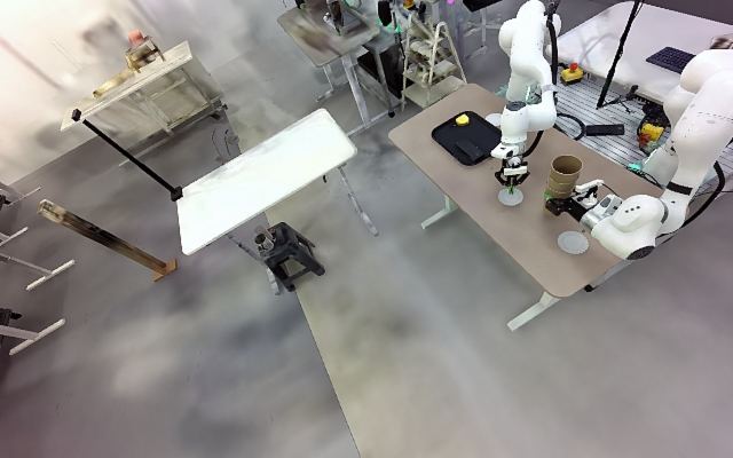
Q: Can you see whether the shelf rack at (434, 93) or the white coaster at (578, 245) is farther from the camera?
A: the shelf rack
Q: Measure how far the shelf rack at (434, 93) and the brown cup at (570, 168) are from each other.
A: 2.14 meters
Q: Depth reading at the brown cup at (570, 168)?
A: 1.04 meters
